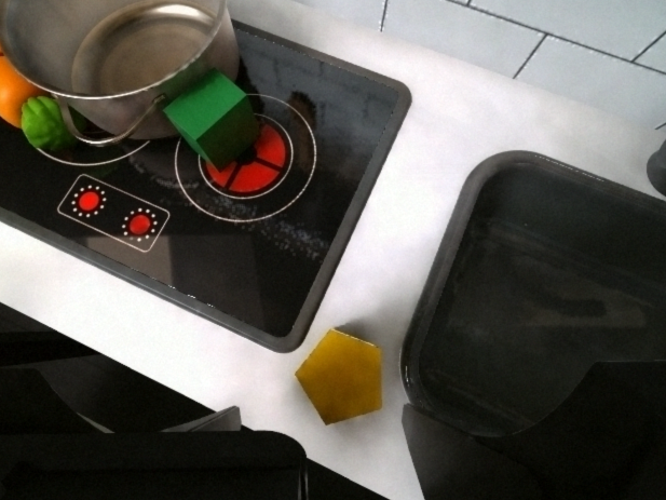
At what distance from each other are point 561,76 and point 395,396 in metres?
0.23

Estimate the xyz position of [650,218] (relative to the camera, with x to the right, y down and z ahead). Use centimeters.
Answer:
(19.9, -2.0, 20.4)

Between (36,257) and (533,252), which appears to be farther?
(533,252)

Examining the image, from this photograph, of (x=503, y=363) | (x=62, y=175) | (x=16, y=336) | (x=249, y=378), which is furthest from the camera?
(x=16, y=336)

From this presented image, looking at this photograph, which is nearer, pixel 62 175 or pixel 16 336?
pixel 62 175

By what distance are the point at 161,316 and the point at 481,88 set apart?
25.6cm

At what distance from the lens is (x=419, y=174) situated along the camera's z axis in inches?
8.19

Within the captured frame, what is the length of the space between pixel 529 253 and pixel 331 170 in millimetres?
174

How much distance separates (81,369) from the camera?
70.1 centimetres

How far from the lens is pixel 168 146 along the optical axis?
0.682 feet

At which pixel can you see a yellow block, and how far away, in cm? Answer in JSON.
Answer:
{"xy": [334, 372], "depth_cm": 14.3}

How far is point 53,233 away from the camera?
19.4cm

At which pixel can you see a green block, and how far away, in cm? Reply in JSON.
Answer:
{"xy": [222, 119], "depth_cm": 17.2}

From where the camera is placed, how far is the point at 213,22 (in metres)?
0.23

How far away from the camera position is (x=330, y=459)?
17.0 cm

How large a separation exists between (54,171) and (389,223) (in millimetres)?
216

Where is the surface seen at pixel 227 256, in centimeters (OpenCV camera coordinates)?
(-6.4, 0.4, 19.1)

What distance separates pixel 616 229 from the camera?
0.22 m

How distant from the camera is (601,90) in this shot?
0.21 metres
